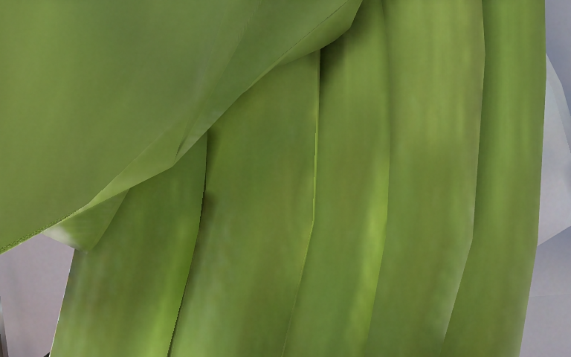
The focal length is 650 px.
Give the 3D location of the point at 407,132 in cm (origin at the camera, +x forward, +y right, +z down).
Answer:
(7.6, 1.4, -0.5)

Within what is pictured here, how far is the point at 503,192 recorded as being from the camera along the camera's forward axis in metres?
0.08

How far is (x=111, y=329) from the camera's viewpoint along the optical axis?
2.98 inches

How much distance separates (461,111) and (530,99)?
0.037ft

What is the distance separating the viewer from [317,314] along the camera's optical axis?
7.9 cm

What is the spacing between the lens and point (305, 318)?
0.08 m

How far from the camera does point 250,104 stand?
0.07 meters

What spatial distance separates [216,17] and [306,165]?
3.1cm

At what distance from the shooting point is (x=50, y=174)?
0.140ft

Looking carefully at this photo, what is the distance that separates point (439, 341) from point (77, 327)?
45mm

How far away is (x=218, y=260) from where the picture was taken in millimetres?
76

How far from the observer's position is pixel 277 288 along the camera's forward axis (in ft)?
0.25

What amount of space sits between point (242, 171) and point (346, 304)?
0.84 inches

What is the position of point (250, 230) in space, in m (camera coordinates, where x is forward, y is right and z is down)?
(0.074, -0.004, 0.006)

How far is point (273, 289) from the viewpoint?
0.251 feet

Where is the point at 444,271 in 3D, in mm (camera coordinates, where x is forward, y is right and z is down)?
(81, 20, 12)

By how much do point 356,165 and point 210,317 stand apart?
25mm
